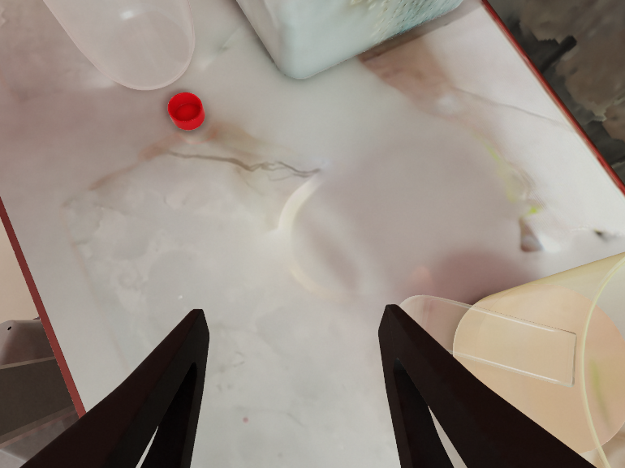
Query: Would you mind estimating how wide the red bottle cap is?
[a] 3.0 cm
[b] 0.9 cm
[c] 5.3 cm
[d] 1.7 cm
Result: a
